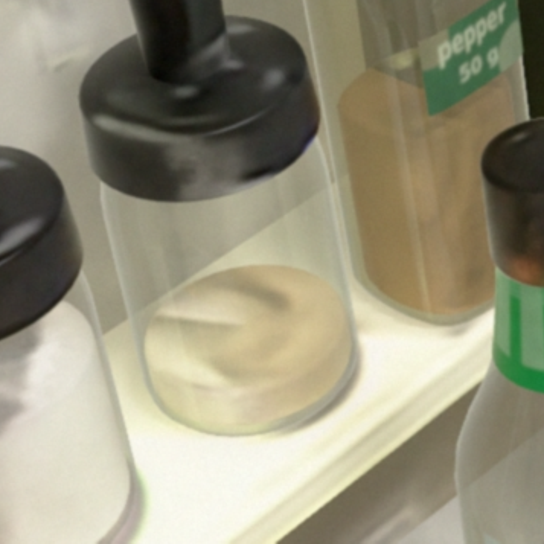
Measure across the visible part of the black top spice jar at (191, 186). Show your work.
Physical span ≈ 6.1 cm
Edge pixels: (102, 209), (324, 153)
Apparent span = √((324 − 102)² + (209 − 153)²) = 229 px
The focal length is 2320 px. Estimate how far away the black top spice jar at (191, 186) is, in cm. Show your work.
Distance from the camera = focal length × physical span ÷ apparent span = 2320 × 6.1 ÷ 229 = 61.8 cm
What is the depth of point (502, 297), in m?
0.545
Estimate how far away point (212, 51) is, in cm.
59.7
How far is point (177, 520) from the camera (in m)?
0.621
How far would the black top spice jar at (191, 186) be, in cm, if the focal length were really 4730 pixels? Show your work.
Distance from the camera = focal length × physical span ÷ apparent span = 4730 × 6.1 ÷ 229 = 126.0 cm
